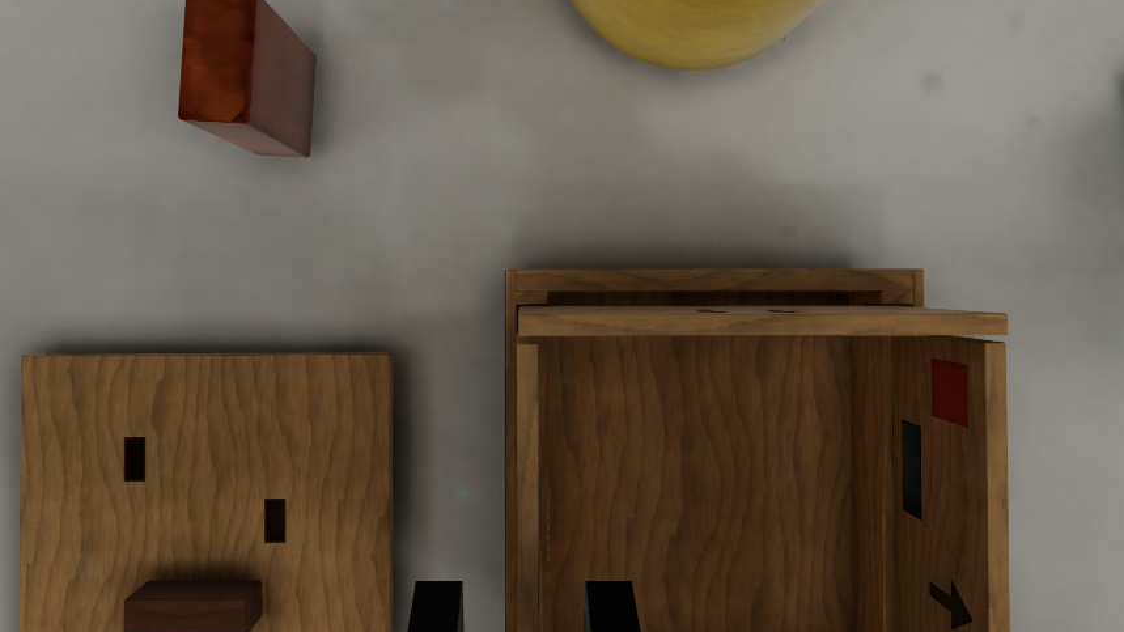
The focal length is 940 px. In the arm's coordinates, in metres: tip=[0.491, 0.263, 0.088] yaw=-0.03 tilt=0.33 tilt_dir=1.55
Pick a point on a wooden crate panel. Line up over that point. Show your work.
Wooden crate panel: at (530, 558)
Spot straight below the gripper: (523, 604)
Offset right in the image: about 0.002 m
Offset up in the image: about 0.008 m
Image right, in the arm's axes = (cos(yaw), sin(yaw)) = (cos(-0.03), sin(-0.03)) = (1.000, -0.030)
Image up, in the arm's axes = (-sin(yaw), cos(yaw)) = (0.030, 1.000)
Move = offset right * image right + offset up * image up = 0.002 * (1.000, -0.030) + 0.008 * (0.030, 1.000) = (0.002, 0.008) m
Goal = tip + move = (0.491, 0.263) + (0.002, 0.008) = (0.493, 0.271) m
Length of the move = sqrt(0.002^2 + 0.008^2) = 0.008 m
Already lined up (within 0.02 m)? 0.008 < 0.02, so yes
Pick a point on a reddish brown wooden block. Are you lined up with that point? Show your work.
Reddish brown wooden block: at (244, 84)
Spot straight below the gripper: (523, 604)
Offset right in the image: about -0.059 m
Offset up in the image: about 0.099 m
Image right, in the arm's axes = (cos(yaw), sin(yaw)) = (cos(-0.03), sin(-0.03)) = (1.000, -0.030)
Image up, in the arm's axes = (-sin(yaw), cos(yaw)) = (0.030, 1.000)
Move = offset right * image right + offset up * image up = -0.059 * (1.000, -0.030) + 0.099 * (0.030, 1.000) = (-0.056, 0.101) m
Goal = tip + move = (0.491, 0.263) + (-0.056, 0.101) = (0.435, 0.364) m
Length of the move = sqrt((-0.056)^2 + 0.101^2) = 0.115 m
Lined up (within 0.02 m)? 0.115 >= 0.02, so no
